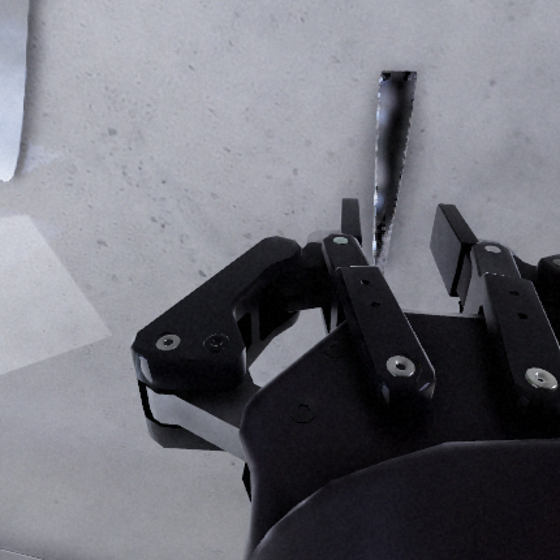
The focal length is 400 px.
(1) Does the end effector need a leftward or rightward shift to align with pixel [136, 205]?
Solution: left
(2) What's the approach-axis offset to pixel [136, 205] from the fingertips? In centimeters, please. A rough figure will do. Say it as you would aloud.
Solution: three centimetres
